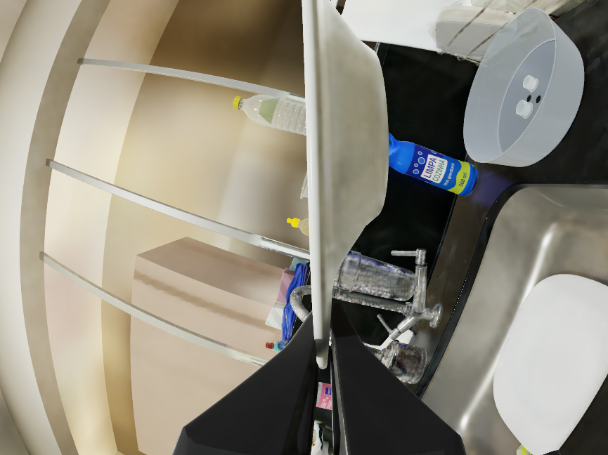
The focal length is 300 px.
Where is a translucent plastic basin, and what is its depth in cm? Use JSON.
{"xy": [523, 123], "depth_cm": 40.6}
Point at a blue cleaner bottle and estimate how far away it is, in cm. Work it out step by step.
Pixel: (410, 165)
Edges: (423, 181), (435, 151)
Apparent size = √((435 − 423)² + (181 − 151)²) = 32 px
True size ≈ 6.2 cm
Depth = focal length × true size ÷ apparent size = 300 × 6.2 ÷ 32 = 58.1 cm
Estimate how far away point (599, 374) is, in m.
0.251
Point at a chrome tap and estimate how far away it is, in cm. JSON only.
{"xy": [385, 282], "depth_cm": 48.9}
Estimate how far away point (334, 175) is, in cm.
9.9
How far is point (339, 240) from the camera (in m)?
0.114
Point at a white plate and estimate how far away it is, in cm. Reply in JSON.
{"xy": [333, 126], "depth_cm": 9.5}
